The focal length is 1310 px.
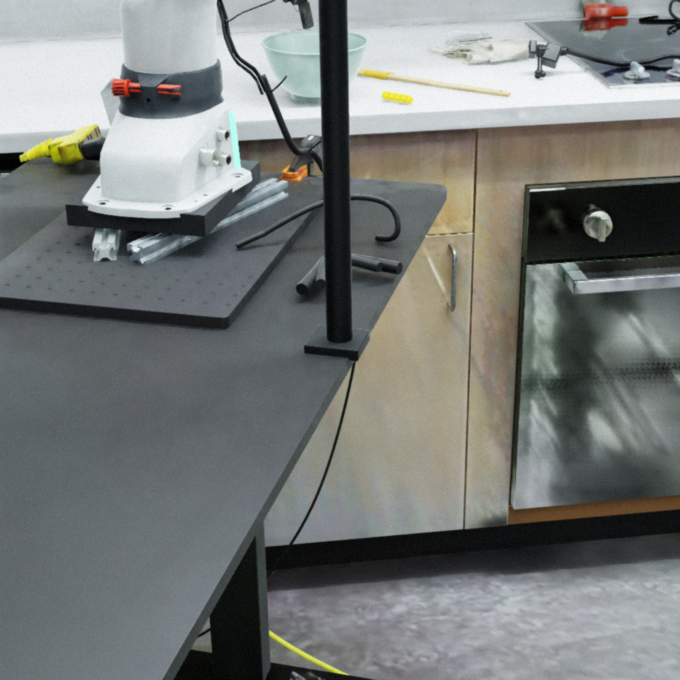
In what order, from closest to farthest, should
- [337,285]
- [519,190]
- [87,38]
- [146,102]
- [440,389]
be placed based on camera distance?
[337,285], [146,102], [519,190], [440,389], [87,38]

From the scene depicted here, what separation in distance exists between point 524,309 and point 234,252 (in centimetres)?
77.8

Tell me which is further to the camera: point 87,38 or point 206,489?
point 87,38

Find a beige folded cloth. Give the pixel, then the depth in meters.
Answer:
(503, 48), 2.252 meters

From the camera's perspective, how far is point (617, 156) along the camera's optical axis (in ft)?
6.840

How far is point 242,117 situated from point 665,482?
1006 mm

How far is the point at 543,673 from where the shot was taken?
2159 millimetres

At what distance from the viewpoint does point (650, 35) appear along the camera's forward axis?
7.907ft

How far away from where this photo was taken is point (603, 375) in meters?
2.228

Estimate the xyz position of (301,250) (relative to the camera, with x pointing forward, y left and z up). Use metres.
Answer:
(1.544, 0.045, 0.106)

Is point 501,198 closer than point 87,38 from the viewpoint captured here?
Yes

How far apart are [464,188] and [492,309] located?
8.63 inches

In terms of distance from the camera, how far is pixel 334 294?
127.4cm

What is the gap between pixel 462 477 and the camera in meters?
2.303

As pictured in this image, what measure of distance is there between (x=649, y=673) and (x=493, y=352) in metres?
0.586

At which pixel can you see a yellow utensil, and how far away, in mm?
[364, 72], 2179 mm

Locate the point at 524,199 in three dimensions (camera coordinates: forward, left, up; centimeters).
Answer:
(210.2, -29.6, 22.5)

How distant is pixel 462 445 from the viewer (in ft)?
7.464

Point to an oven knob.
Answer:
[593, 223]

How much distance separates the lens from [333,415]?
2.214 metres
